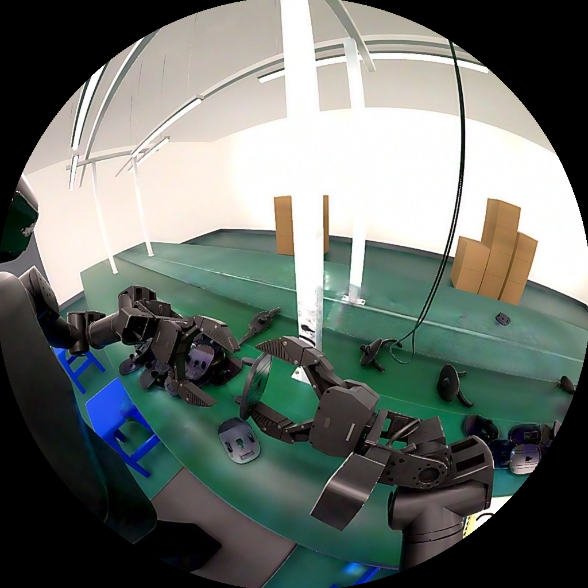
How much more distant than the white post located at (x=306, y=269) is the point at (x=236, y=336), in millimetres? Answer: Depth difference is 367 millimetres.
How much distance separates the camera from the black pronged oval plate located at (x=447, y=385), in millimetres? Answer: 417 millimetres.
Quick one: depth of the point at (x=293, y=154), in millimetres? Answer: It's 276 millimetres away.
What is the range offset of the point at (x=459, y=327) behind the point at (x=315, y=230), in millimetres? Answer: by 343 millimetres
